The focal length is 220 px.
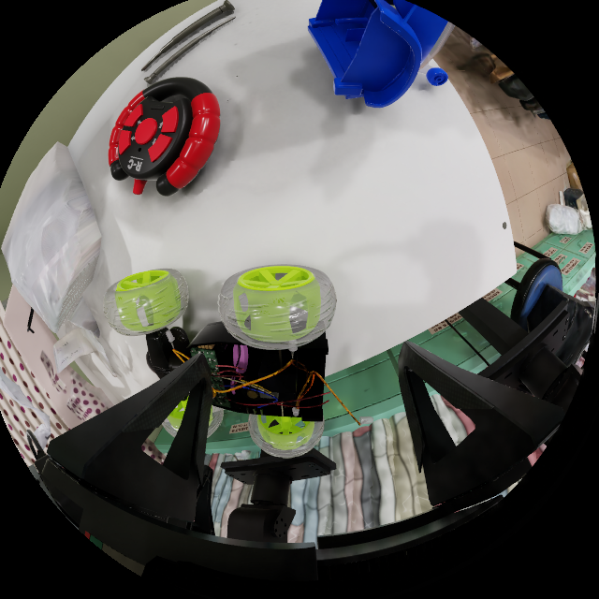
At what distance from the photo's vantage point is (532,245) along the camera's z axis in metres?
0.950

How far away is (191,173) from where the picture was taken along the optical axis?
0.379ft

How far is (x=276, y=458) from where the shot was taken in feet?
0.959

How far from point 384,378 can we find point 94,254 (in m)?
1.114

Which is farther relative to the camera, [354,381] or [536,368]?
[354,381]

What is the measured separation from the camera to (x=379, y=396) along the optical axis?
0.895 m

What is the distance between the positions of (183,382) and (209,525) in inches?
6.17

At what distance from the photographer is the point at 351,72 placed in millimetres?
69

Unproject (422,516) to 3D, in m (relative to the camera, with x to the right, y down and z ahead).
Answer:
(0.044, 0.077, 0.041)

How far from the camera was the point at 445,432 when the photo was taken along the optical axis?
0.230ft

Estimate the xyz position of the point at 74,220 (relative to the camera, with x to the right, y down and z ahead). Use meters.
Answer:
(-0.212, -0.074, 0.119)

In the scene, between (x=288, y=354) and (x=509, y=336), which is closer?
(x=288, y=354)

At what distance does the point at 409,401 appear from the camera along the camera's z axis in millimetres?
84

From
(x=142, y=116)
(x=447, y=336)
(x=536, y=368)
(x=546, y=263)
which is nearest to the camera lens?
(x=142, y=116)

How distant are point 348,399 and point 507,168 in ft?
5.762

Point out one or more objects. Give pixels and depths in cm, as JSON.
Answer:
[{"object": "white plastic bag", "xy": [71, 248], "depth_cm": 11.7}, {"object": "black metal stool", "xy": [524, 303], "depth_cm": 42.7}]

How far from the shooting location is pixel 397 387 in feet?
2.898

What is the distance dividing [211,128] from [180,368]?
0.452 feet
